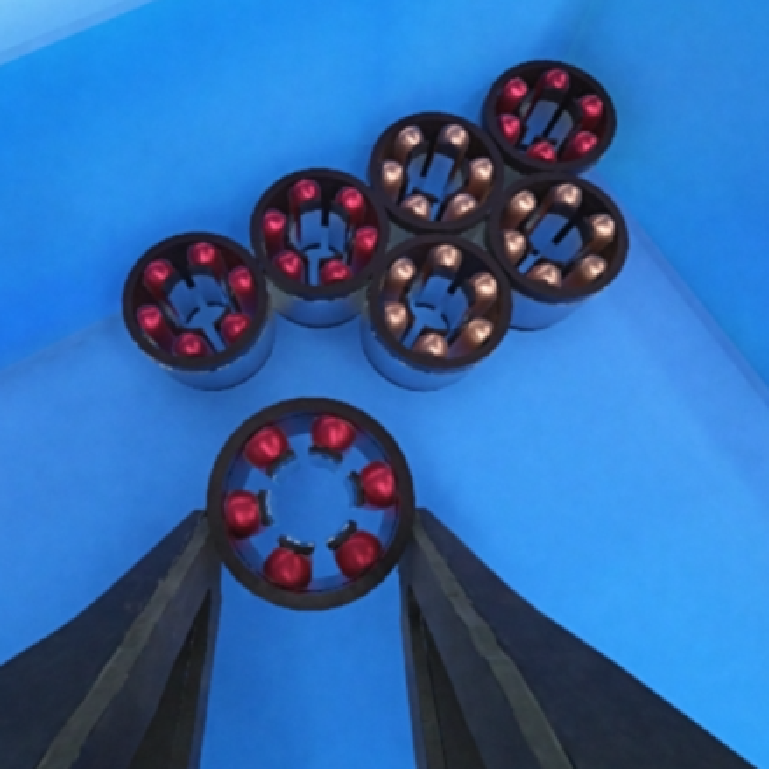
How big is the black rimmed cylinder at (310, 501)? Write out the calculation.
Real size: about 3.5 cm
Opposite edges: (310, 398), (310, 611)
Size in pixels = 611 - 398 = 213 px
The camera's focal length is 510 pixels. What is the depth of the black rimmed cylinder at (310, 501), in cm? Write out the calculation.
Distance from the camera = focal length * real size / size in pixels = 510 * 3.5 / 213 = 8.4 cm
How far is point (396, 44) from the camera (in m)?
0.113
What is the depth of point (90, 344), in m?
0.144
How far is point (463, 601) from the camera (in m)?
0.062
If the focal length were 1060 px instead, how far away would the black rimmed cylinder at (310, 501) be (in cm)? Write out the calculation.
Distance from the camera = focal length * real size / size in pixels = 1060 * 3.5 / 213 = 17.4 cm
